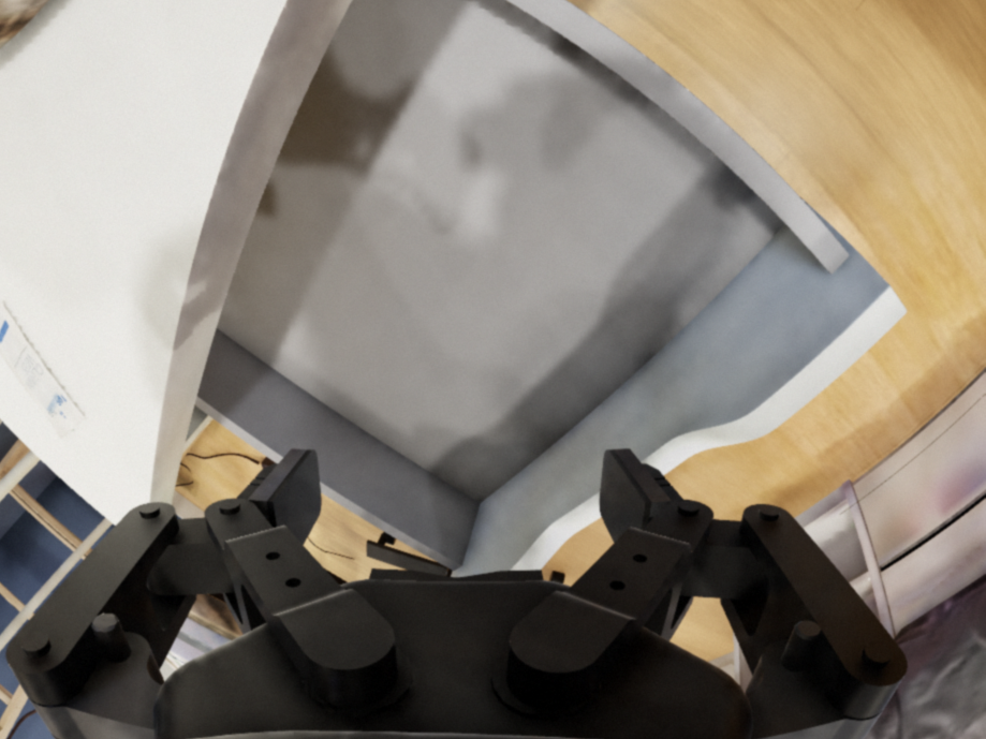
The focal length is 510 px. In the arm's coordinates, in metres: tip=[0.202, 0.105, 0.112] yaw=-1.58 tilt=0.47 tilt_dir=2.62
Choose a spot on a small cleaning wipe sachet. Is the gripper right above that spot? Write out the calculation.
Small cleaning wipe sachet: pixel (60, 411)
Where the gripper would land: (526, 271)
Gap right in the picture ≈ -0.235 m
Gap up in the picture ≈ -0.036 m
Picture right, in the arm's axes = (cos(yaw), sin(yaw)) = (cos(-1.58), sin(-1.58)) = (-0.009, -1.000)
Picture up, in the arm's axes = (-sin(yaw), cos(yaw)) = (1.000, -0.009)
Move = gap right × picture right + gap up × picture up = -0.235 × (-0.009, -1.000) + (-0.036) × (1.000, -0.009) = (-0.034, 0.235) m
Target = tip + move = (0.202, 0.105) + (-0.034, 0.235) = (0.168, 0.340) m
Distance to move = √((-0.034)² + 0.235²) = 0.237 m
Lined up (within 0.02 m)? 0.237 ≥ 0.02, so no
